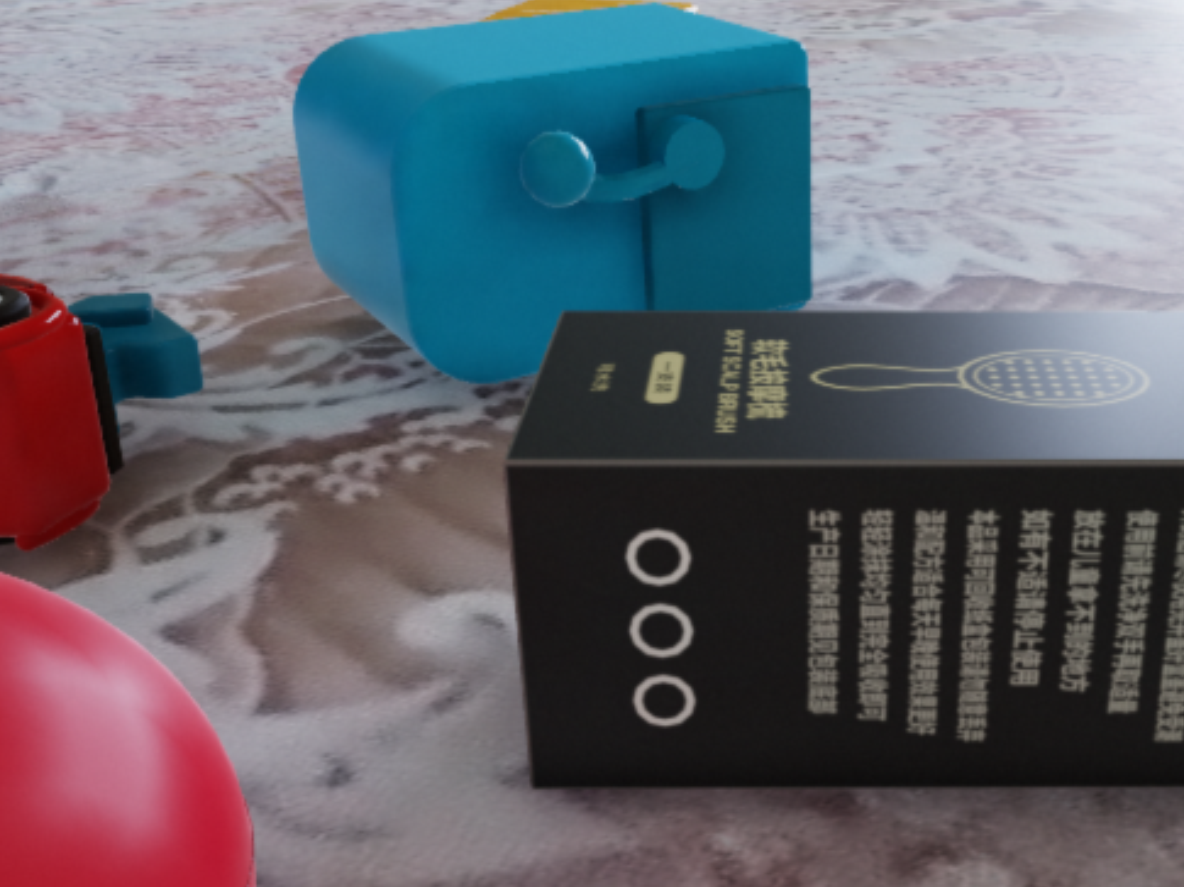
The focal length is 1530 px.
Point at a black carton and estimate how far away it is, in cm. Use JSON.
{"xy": [801, 482], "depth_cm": 13.9}
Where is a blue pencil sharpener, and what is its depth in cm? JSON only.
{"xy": [684, 113], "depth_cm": 24.4}
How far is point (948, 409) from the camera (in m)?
0.148
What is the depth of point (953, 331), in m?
0.167
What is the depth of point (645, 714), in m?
0.149
